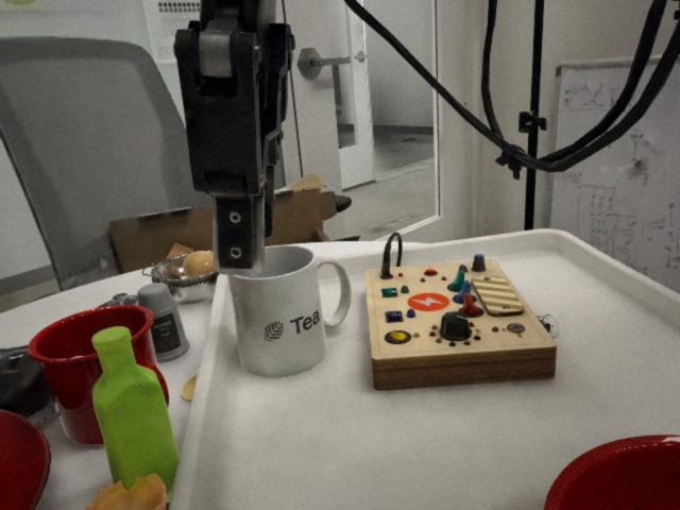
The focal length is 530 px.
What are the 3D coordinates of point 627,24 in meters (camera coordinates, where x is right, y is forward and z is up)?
(0.973, 1.783, 0.779)

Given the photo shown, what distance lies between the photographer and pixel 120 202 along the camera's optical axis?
1.115m

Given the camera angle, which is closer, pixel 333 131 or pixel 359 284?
pixel 359 284

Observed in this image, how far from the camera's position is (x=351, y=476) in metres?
0.349

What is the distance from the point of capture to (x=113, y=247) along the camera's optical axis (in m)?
1.079

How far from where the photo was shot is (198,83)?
0.178m

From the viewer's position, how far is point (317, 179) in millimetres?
1194

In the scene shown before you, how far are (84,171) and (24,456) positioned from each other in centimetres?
78.6

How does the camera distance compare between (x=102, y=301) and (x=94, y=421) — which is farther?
(x=102, y=301)

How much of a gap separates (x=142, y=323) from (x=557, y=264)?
482 mm

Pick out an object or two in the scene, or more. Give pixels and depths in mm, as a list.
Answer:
- wooden busy board [420,330]: 461 mm
- green bottle [138,419]: 322 mm
- white mug [287,323]: 450 mm

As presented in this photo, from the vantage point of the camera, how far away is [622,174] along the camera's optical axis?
6.243 ft

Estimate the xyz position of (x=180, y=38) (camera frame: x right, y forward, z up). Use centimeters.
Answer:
(-5.0, 16.4, 6.7)

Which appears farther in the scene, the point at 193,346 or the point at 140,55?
the point at 140,55

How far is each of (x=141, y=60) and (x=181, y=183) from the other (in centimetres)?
28.6

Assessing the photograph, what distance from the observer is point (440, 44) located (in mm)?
2032

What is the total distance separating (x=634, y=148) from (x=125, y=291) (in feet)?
5.911

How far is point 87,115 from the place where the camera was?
1.072 m
